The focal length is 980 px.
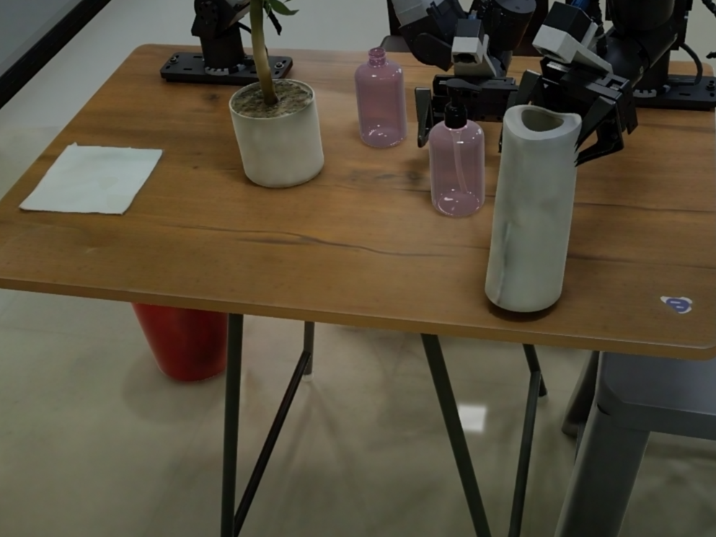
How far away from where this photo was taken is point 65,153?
1.38m

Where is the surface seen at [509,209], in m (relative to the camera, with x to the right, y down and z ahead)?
(0.148, -0.058, 0.966)

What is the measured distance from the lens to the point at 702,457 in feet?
5.71

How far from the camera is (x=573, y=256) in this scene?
111.0 cm

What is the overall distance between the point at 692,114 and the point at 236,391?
0.72 metres

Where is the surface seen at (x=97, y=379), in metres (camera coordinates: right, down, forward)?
(-0.550, 0.235, 2.081)

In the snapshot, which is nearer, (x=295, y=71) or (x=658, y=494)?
(x=295, y=71)

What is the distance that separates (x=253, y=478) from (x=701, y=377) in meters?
0.78

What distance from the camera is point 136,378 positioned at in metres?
2.07

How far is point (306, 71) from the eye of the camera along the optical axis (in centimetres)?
151.3

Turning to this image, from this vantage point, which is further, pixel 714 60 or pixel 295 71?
pixel 714 60

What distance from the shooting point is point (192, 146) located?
1370 mm

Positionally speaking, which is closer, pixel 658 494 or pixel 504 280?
pixel 504 280

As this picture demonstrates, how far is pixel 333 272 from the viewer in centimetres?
112.6

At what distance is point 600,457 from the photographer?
1.36m

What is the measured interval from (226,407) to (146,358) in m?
0.80

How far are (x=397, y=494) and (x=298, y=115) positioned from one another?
2.688 ft
